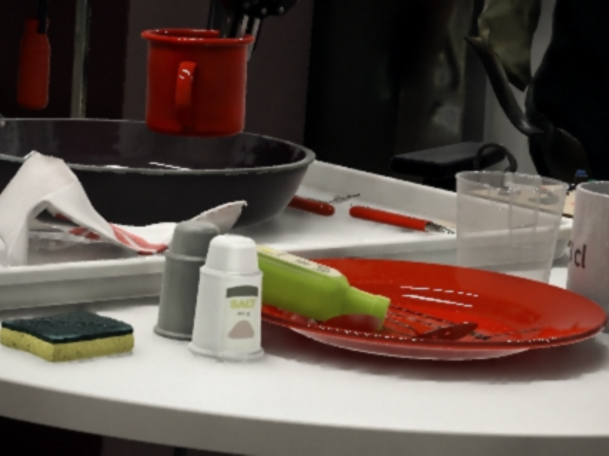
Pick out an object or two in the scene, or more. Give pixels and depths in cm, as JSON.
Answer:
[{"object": "dark red utensil", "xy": [441, 337], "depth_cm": 129.9}, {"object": "clear plastic cup", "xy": [502, 215], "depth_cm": 148.0}, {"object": "red mug", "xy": [180, 66], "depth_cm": 165.2}, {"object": "sponge", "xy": [69, 342], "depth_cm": 122.7}, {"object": "small white shaker", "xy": [217, 311], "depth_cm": 126.1}, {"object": "white towel", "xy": [56, 188], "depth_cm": 146.7}]

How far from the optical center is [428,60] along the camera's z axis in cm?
296.6

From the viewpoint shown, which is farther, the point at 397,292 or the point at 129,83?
the point at 129,83

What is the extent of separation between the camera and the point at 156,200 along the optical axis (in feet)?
5.247

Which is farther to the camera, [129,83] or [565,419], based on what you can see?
[129,83]

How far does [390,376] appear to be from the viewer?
125.4 cm

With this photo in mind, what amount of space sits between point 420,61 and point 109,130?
1.138 m

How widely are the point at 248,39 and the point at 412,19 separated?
1.266 m

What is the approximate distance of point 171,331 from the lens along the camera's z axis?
1306mm

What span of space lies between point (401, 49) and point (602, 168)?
0.344m

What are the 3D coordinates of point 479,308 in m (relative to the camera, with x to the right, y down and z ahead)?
(0.122, 0.056, 1.447)

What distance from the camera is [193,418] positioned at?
114.3 cm

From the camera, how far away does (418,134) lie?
2978mm

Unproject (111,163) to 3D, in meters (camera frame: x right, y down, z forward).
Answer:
(-0.173, -0.058, 1.872)

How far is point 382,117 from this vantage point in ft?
9.730

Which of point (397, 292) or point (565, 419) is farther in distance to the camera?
point (397, 292)

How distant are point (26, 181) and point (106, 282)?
0.489 feet

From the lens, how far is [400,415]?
3.825ft
